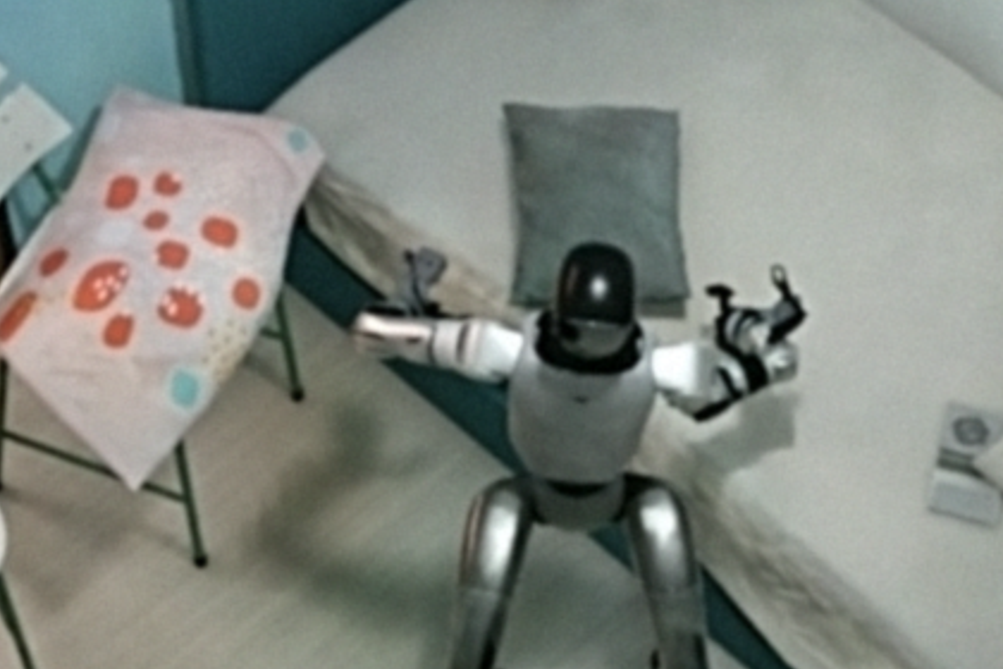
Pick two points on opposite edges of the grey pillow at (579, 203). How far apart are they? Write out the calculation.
True span: about 26.6 cm
Edge pixels: (518, 205), (678, 201)
Apparent span = sqrt((678 - 518)^2 + (205 - 201)^2) = 160 px
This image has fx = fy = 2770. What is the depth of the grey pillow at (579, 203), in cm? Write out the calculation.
Depth = focal length * true span / apparent span = 2770 * 26.6 / 160 = 460.5 cm
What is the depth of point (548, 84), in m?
4.749
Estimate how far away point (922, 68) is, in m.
4.803
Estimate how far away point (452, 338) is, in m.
3.852
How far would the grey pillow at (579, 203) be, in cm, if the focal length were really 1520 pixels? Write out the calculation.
Depth = focal length * true span / apparent span = 1520 * 26.6 / 160 = 252.7 cm
